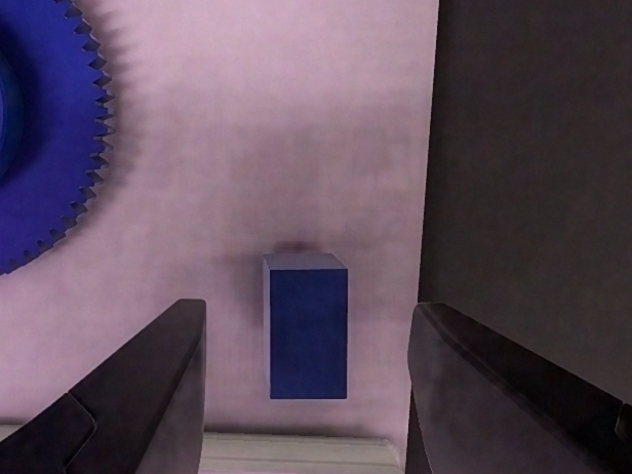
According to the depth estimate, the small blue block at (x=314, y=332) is 116 millimeters from the camera.
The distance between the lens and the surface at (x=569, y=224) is 154 millimeters.
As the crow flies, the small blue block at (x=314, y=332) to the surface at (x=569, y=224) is 65 millimeters.
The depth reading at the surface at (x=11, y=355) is 136 millimeters.
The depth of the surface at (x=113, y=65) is 132 millimeters.
